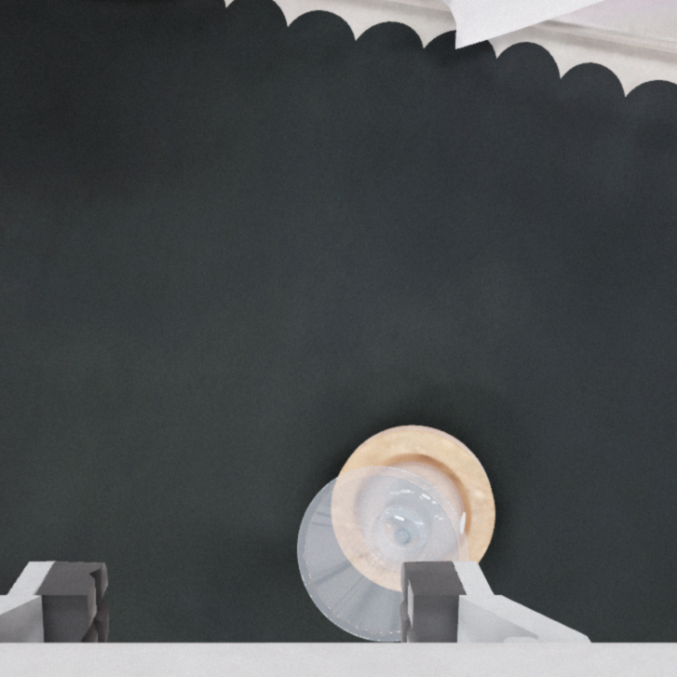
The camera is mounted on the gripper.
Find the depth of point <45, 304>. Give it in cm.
49.2 centimetres from the camera.

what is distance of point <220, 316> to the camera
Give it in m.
Close to 0.481 metres.

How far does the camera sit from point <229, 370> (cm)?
Somewhere near 48.0 centimetres.

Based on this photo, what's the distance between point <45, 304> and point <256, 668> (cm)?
Roughly 40.9 centimetres.

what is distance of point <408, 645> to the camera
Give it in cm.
Estimated at 12.7 centimetres.

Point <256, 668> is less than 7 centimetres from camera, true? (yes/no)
No.

